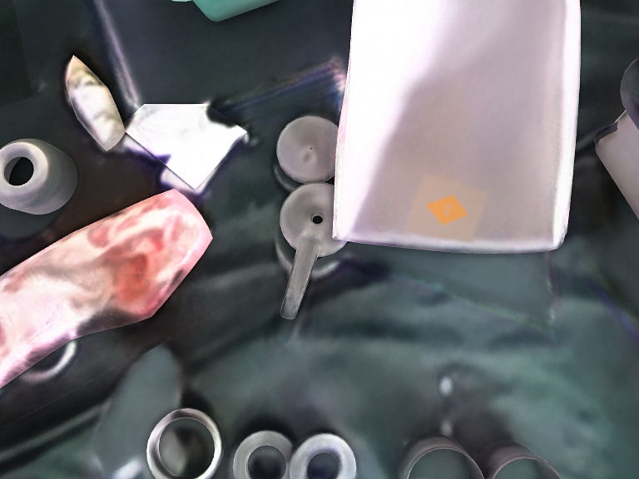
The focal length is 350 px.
Range to the sleeve seen at x=42, y=199?
318 mm

How far does the spot at pixel x=484, y=249 lie from the point of view of this shot?
329 mm

If I'm looking through this camera, how far away is the grey utensil seen at x=292, y=210?
323 mm

how far the sleeve seen at x=42, y=199 from the grey utensil seen at x=292, y=210
227 mm

The spot at pixel x=392, y=60 is how far from the spot at pixel x=475, y=128?
101 mm

Find the depth of the spot at pixel x=392, y=60.
325 mm

